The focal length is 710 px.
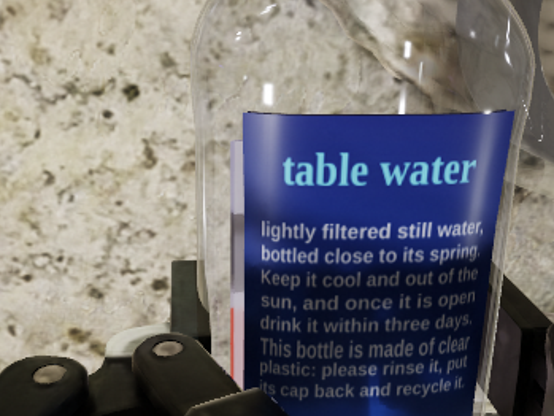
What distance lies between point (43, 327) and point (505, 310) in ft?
0.66

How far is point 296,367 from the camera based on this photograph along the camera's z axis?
0.13m

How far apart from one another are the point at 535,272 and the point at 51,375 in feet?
0.88

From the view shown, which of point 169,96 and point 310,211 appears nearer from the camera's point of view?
point 310,211

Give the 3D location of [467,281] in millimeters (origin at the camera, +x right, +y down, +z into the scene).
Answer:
(33, 13, 125)

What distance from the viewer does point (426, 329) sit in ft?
0.41

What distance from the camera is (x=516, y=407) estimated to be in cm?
13.5

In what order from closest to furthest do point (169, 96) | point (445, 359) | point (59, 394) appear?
point (59, 394) < point (445, 359) < point (169, 96)

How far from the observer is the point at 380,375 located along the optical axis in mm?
128

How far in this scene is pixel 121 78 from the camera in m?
0.26

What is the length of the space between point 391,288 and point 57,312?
7.58 inches

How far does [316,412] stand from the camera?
12.9 cm

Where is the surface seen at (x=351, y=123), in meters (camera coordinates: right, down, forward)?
(0.012, -0.013, 0.112)

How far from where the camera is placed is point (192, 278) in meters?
0.15

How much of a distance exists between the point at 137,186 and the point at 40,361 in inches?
6.47

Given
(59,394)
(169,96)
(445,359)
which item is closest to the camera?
(59,394)

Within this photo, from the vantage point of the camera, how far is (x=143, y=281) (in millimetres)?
284

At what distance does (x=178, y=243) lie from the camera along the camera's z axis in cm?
28.2

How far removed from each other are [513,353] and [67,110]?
18.1 centimetres

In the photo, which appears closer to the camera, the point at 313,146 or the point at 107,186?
the point at 313,146

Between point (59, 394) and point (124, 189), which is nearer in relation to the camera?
point (59, 394)

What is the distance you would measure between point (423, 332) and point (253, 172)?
42mm

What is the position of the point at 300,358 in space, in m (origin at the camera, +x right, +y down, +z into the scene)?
(0.004, 0.026, 0.126)
